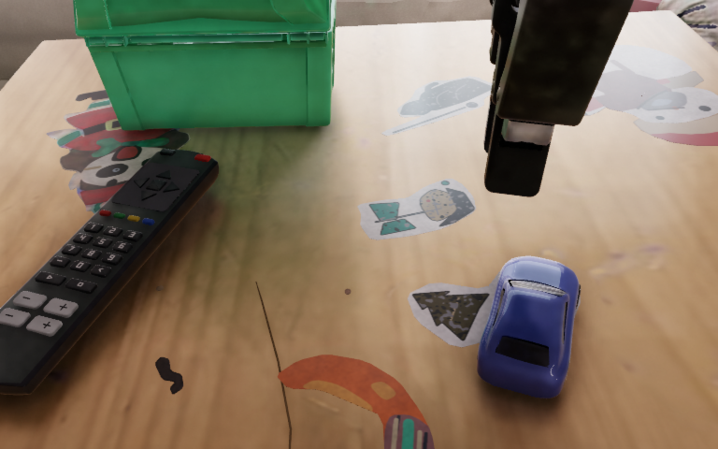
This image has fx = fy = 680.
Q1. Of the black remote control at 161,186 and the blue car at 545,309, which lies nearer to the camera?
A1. blue car

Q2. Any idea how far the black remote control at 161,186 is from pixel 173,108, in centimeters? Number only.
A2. 8.9

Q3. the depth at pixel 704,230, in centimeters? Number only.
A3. 32.0

